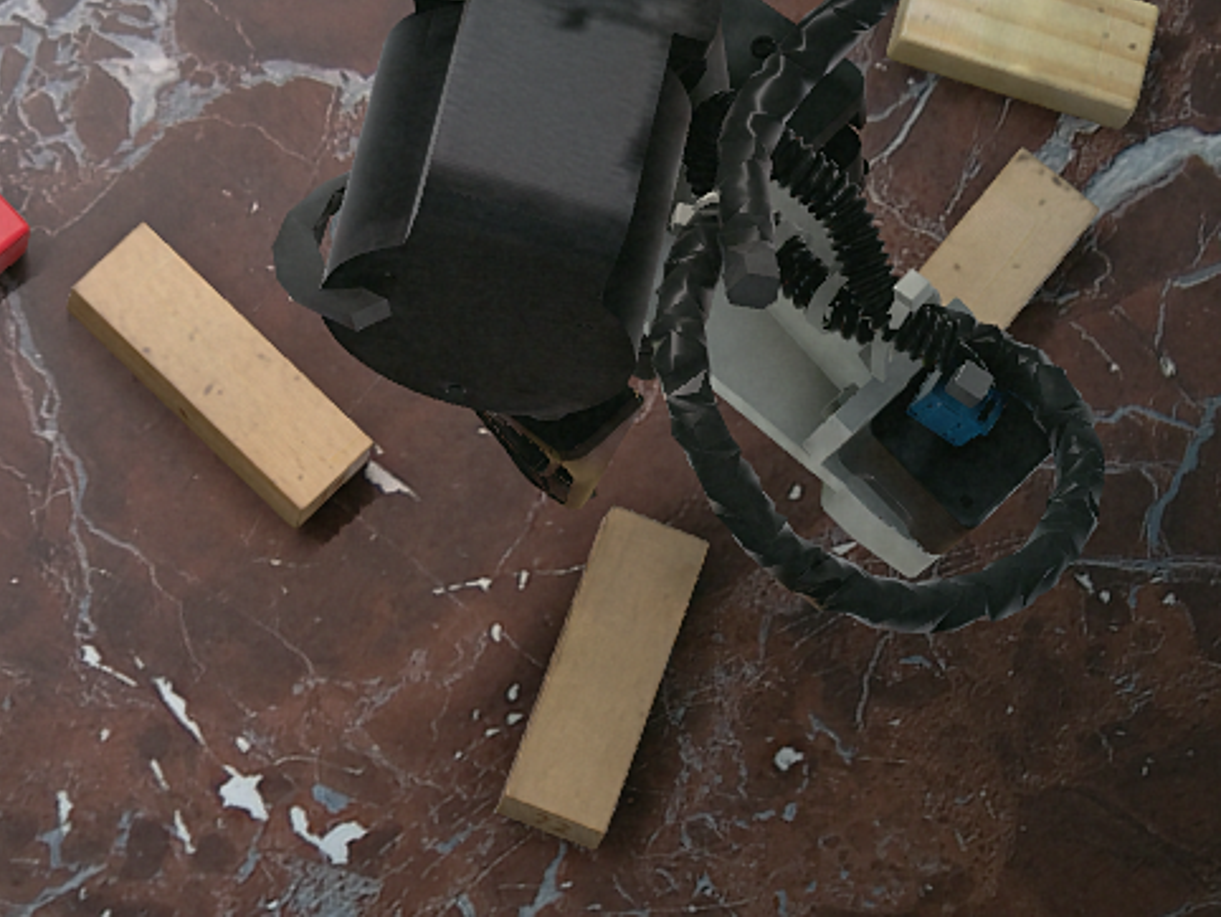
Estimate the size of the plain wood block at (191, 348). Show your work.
Real span: about 7.6 cm
Edges: (101, 261), (336, 488)
Apparent span = sqrt((336 - 101)^2 + (488 - 261)^2) = 327 px
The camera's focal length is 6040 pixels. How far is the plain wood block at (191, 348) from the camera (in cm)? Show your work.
Depth = focal length * real span / apparent span = 6040 * 7.6 / 327 = 140.4 cm
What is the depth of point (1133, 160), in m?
1.46
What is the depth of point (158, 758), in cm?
137.1
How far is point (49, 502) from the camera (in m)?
1.39
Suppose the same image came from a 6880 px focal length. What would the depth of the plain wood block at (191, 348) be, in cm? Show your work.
Depth = focal length * real span / apparent span = 6880 * 7.6 / 327 = 159.9 cm
